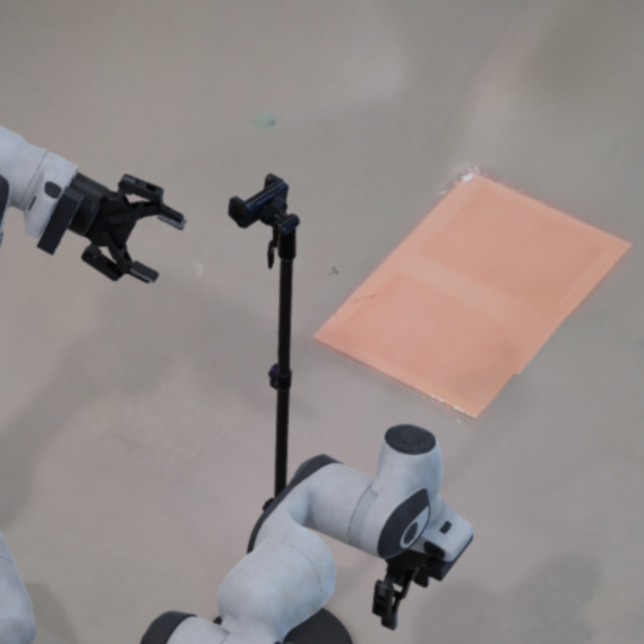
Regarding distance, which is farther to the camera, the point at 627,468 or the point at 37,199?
the point at 627,468

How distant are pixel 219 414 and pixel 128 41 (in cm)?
93.8

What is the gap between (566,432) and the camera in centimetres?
531.5

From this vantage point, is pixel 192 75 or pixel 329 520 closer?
pixel 329 520

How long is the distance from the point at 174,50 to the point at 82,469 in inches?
40.28

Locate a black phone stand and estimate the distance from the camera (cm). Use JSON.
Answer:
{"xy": [266, 204], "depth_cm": 434.7}

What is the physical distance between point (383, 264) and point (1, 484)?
2.582ft

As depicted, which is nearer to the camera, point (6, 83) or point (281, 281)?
point (281, 281)

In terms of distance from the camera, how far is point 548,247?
5618mm

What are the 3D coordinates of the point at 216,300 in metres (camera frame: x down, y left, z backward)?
(-0.036, 0.174, -5.518)

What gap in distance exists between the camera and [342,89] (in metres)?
5.90

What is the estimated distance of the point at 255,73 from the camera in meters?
5.93

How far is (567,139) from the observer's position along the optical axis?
5811 mm

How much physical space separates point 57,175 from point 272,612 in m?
0.70

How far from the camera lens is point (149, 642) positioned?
413.7 centimetres

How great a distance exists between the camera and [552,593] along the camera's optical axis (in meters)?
5.08

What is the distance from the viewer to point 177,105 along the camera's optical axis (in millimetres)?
5861

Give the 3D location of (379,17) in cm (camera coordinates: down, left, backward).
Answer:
(-54.9, -10.4, -603.9)
